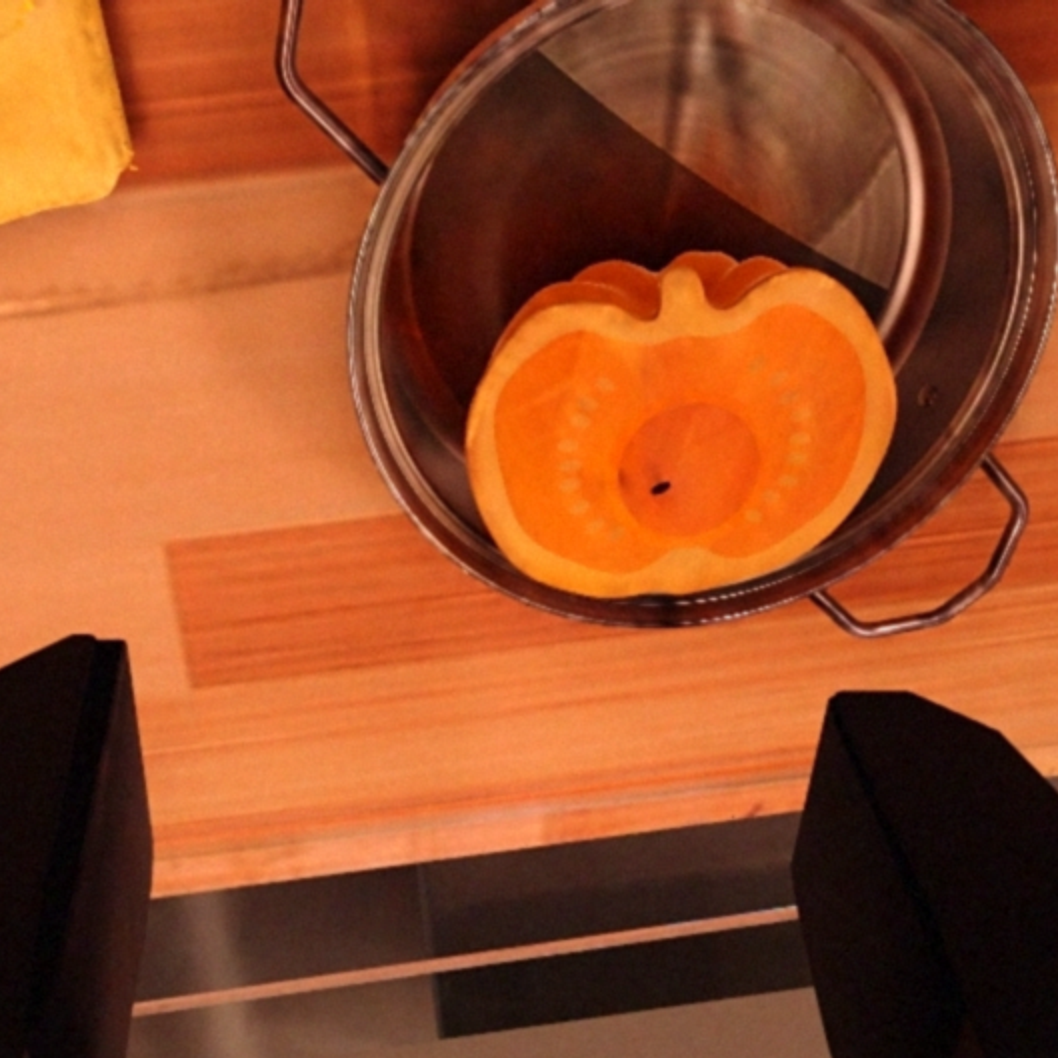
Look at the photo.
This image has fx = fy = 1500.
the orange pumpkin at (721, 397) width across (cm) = 6.2
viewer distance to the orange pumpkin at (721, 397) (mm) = 212
